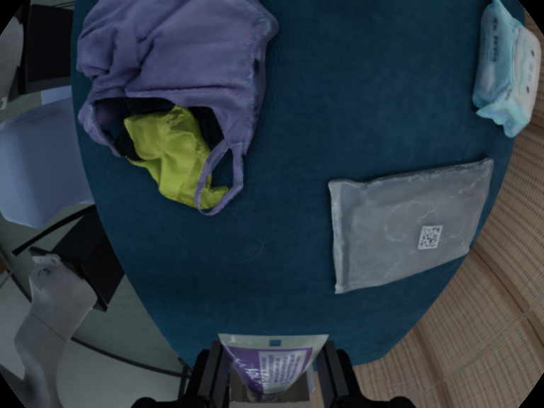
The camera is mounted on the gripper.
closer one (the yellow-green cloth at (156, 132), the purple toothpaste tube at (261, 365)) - the purple toothpaste tube
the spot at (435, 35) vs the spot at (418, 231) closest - the spot at (435, 35)
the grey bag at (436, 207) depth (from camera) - 0.232 m
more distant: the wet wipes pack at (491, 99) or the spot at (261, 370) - the wet wipes pack at (491, 99)
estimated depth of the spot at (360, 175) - 0.244 m
